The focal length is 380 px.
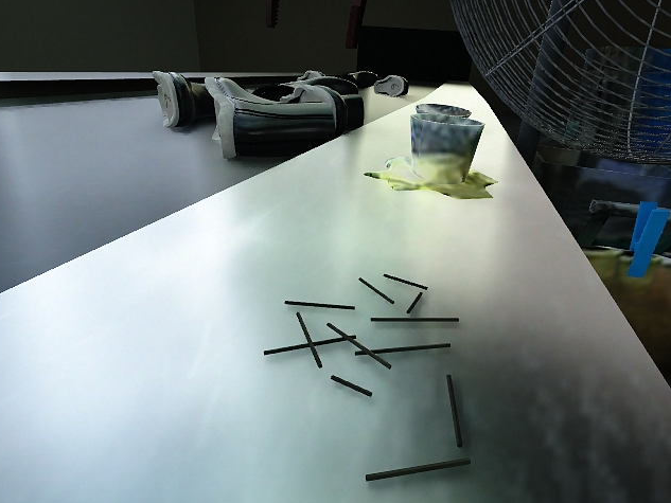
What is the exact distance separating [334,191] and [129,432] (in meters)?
0.21

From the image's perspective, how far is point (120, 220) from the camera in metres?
0.30

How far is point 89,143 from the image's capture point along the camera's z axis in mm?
522

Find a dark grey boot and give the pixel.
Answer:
(246,118)

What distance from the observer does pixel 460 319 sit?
0.14 meters

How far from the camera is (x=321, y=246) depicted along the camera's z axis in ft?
0.63

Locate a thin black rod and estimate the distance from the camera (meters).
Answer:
[465, 462], 0.086 meters

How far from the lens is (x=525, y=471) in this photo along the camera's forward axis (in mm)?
87

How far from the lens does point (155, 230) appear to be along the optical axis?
0.20 metres

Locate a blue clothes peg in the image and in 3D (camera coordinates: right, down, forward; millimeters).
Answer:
[647,233], at (247, -14, 289)

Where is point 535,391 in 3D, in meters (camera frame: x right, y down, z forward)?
(0.059, 0.041, 0.109)

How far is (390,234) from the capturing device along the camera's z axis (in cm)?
20.9

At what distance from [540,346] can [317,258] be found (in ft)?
0.32

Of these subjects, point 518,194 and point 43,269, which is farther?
point 518,194

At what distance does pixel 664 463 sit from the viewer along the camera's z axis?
0.09 meters

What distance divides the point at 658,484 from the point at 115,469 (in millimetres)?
122

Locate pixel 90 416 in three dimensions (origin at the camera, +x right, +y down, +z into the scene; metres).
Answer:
(-0.060, 0.041, 0.098)

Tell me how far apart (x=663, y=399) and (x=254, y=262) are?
0.15 m

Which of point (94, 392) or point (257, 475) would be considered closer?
point (257, 475)

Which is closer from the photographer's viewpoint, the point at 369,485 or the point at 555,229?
the point at 369,485
